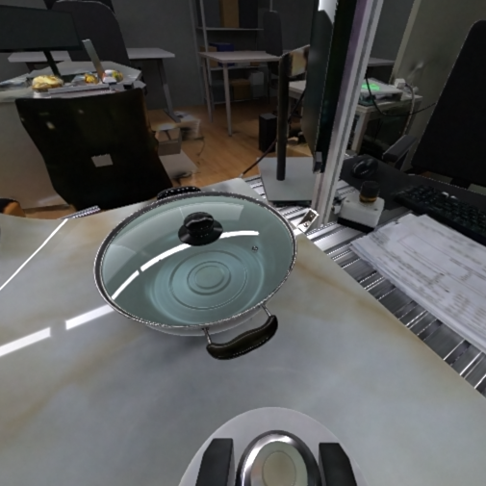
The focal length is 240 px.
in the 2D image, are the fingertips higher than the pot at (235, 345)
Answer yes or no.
no

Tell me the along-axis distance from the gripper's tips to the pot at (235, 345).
about 15 cm

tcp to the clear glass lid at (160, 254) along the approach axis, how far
about 23 cm

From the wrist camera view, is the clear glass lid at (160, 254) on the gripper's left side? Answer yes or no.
yes

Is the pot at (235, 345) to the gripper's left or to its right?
left

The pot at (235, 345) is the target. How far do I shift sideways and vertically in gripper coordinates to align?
left by 4 cm, down by 6 cm

